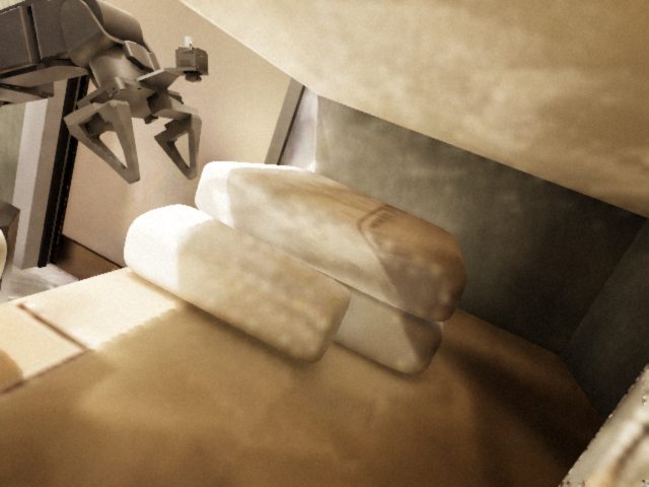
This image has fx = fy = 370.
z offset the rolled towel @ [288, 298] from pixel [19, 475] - 14.2cm
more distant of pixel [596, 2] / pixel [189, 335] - pixel [189, 335]
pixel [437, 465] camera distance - 28.2cm
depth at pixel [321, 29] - 22.5cm
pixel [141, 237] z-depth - 34.9cm
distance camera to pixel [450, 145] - 61.5cm
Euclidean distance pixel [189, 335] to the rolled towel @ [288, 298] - 9.0cm
